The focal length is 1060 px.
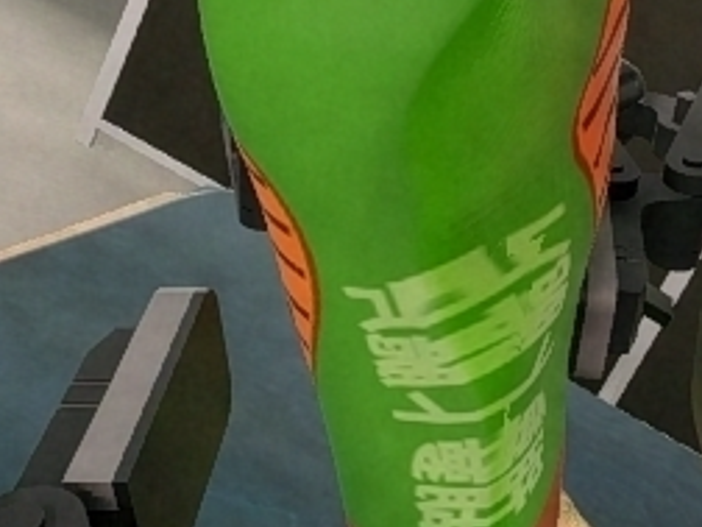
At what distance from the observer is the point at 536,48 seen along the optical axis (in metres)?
0.130

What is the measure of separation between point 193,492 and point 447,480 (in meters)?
0.045

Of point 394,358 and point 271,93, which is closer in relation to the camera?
point 271,93

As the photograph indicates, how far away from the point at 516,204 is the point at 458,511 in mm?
53

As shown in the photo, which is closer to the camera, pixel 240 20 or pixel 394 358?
pixel 240 20

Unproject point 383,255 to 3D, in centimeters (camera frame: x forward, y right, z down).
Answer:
(13.8, 0.4, -0.1)

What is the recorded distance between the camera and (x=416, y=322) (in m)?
0.145

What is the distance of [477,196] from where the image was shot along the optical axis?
13.9cm

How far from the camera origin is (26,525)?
0.346 feet

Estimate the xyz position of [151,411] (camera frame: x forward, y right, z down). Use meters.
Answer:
(0.121, -0.022, 0.016)

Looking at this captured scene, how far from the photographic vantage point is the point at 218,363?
0.147 m

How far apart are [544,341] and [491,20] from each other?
2.25 inches

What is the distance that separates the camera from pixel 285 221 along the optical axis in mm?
141

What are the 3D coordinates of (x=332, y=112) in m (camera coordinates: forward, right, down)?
(0.124, -0.002, -0.018)

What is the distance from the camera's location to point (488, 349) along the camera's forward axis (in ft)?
0.497

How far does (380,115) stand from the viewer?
123 mm

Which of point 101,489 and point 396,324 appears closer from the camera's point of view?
point 101,489

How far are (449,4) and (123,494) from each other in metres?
0.063

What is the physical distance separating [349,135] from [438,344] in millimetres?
37

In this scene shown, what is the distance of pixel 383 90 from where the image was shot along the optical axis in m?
0.122

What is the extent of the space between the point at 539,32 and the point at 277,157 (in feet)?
0.118
